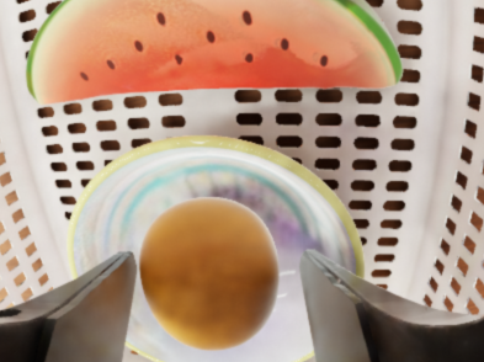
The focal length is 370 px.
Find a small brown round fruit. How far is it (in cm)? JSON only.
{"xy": [207, 243], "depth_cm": 12.2}
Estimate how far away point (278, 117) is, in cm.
15.1
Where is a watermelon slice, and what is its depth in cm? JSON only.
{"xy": [262, 11], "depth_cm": 9.6}
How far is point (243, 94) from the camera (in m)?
0.149
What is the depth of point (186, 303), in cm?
12.5
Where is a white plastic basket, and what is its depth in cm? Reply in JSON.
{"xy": [442, 134], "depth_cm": 12.9}
